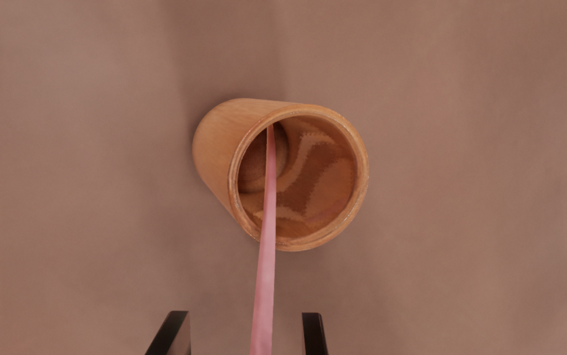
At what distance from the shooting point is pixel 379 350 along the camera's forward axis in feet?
1.423

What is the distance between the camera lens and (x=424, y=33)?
375mm

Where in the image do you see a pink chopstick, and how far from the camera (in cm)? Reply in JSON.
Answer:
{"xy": [266, 283], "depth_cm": 18.1}

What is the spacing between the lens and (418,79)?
383 mm

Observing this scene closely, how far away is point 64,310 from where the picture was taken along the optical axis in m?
0.313

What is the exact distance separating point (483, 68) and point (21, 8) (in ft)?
1.306

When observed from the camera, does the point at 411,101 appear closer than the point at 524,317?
Yes

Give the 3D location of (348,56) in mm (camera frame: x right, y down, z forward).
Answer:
(57, -105, 353)

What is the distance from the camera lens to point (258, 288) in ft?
0.590

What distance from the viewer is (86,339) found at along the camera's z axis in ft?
1.062

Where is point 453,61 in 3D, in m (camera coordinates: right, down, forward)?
(0.165, -0.112, 0.393)

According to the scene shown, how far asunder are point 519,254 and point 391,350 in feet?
0.629

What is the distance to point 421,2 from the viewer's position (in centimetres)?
36.8

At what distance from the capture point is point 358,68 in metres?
0.359

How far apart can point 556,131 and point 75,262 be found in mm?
505

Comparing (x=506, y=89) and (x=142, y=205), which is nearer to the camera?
(x=142, y=205)

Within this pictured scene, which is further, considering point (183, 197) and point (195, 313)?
point (195, 313)

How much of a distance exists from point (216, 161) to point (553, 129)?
413 mm
